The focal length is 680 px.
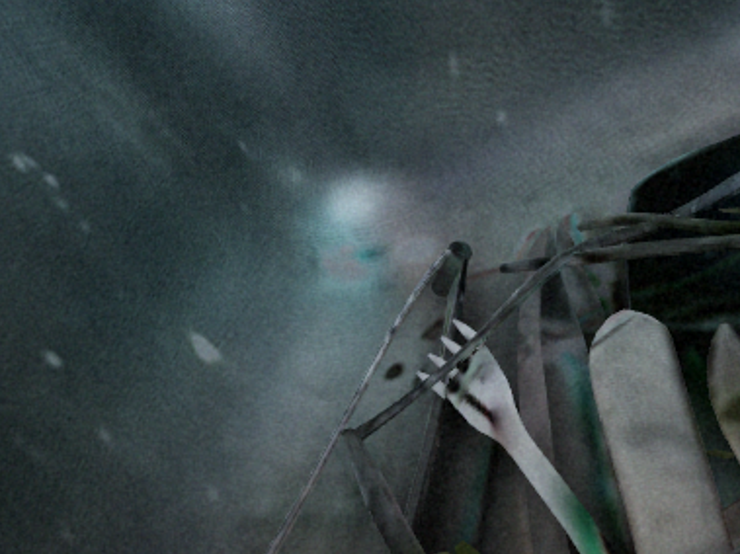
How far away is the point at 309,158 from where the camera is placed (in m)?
0.304

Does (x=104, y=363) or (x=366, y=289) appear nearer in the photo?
(x=104, y=363)

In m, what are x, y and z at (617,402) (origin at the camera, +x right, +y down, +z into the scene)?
(0.058, 0.030, 0.170)

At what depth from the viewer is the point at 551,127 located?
28.1 centimetres

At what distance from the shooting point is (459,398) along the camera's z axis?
0.197 metres

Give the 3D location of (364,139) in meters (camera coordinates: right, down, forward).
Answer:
(-0.003, -0.062, 0.307)

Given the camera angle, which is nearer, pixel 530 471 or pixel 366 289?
pixel 530 471

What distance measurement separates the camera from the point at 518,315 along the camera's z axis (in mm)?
238

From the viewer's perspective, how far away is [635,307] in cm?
20.0

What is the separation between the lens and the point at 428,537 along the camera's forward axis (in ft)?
0.615

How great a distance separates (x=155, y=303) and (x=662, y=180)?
17.5 cm

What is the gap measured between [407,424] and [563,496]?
0.076 metres

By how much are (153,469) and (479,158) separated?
18.0 cm

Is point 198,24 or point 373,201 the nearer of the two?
point 198,24

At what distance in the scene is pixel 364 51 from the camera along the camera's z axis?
0.938 feet

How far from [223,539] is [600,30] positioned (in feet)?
0.731

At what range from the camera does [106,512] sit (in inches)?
7.49
